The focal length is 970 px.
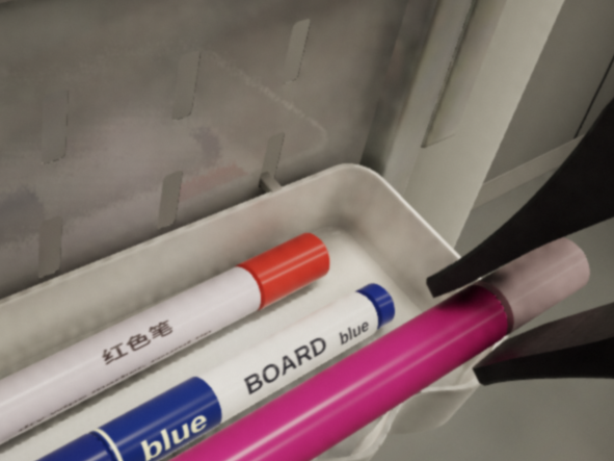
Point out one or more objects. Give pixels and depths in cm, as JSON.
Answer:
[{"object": "blue marker", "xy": [138, 438], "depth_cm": 25.4}, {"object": "white marker", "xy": [155, 328], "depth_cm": 27.8}]

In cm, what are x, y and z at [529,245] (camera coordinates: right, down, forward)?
(4.7, 0.3, 20.6)

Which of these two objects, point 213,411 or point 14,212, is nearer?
point 14,212

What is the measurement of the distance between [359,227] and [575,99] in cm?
107.4

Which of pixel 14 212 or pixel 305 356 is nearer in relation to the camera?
pixel 14 212

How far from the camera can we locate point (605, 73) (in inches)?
53.44

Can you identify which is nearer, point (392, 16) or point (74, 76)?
point (74, 76)

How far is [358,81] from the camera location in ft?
1.036

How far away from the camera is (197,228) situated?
11.58 inches

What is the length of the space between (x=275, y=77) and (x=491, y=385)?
0.887 meters

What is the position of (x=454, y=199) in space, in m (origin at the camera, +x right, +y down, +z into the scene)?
(0.171, -0.036, 1.131)

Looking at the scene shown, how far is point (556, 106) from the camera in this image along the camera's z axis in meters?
1.314

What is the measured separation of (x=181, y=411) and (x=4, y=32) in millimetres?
111

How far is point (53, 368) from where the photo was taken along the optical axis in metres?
0.260

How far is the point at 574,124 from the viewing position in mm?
1399

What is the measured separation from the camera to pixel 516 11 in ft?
3.142

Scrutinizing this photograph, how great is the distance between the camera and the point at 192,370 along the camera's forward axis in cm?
29.1

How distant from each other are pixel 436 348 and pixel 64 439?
11.0cm
